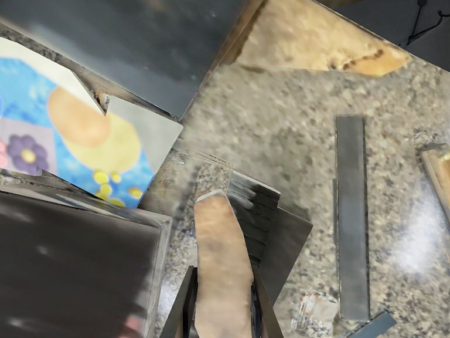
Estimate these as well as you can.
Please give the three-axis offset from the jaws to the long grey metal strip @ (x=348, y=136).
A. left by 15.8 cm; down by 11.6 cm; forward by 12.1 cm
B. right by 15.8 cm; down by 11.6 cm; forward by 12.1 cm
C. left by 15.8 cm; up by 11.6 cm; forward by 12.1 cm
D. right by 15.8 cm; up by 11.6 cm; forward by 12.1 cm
D
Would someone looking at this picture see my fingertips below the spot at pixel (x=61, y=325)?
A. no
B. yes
A
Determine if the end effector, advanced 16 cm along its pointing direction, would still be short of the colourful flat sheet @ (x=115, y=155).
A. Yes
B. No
B
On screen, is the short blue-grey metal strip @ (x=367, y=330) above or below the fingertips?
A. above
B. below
B
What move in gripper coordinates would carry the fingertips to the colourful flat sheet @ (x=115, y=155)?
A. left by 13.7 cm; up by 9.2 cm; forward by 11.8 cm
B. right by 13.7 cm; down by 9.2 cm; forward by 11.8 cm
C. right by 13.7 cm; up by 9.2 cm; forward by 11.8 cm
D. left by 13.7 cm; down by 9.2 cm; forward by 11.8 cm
A
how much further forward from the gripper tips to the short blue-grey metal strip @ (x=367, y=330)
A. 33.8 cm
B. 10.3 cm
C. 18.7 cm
B
